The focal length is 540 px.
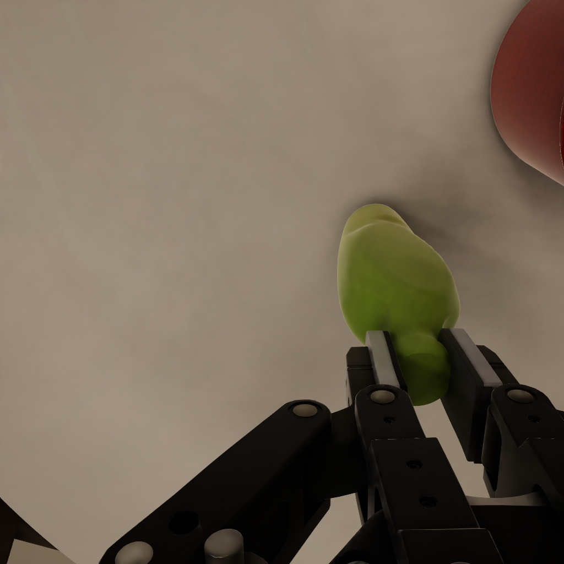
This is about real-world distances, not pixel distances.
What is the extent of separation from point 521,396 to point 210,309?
190 mm

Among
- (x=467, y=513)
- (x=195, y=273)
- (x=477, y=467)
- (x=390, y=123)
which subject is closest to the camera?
(x=467, y=513)

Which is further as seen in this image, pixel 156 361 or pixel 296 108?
pixel 156 361

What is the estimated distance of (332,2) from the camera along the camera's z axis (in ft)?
0.728

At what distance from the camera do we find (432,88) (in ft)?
0.775

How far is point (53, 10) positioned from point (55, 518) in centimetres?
30.5

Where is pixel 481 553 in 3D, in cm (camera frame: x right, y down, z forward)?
(2.6, 3.6, 7.1)

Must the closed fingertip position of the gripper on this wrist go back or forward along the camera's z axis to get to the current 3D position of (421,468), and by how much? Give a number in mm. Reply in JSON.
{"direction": "back", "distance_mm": 76}

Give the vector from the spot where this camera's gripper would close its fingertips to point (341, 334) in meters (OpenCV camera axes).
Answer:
(-0.008, 0.003, 0.124)

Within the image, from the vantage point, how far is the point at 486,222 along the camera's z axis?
0.263 m

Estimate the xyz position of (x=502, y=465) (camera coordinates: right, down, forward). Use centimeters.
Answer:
(4.6, 3.8, 11.5)

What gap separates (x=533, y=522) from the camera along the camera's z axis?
0.089 metres

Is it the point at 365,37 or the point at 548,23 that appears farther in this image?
the point at 365,37

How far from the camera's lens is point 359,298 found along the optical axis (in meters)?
0.179

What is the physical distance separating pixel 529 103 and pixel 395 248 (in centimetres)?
6.9

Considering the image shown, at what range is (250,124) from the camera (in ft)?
0.801

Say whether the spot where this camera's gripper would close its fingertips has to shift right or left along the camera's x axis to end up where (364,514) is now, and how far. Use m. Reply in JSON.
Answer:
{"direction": "left", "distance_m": 0.022}

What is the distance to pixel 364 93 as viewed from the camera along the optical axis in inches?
9.36

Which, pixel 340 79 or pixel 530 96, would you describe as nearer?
pixel 530 96

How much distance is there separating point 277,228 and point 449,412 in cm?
13.8

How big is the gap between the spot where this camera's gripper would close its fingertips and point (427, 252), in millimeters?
53

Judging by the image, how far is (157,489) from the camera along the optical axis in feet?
1.137

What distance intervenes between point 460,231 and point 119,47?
0.176 m

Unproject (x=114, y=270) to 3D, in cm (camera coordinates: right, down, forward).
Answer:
(-8.6, -0.6, 27.8)

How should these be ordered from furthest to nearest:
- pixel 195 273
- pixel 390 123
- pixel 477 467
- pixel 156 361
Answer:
pixel 477 467 > pixel 156 361 > pixel 195 273 > pixel 390 123

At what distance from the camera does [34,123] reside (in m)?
0.245
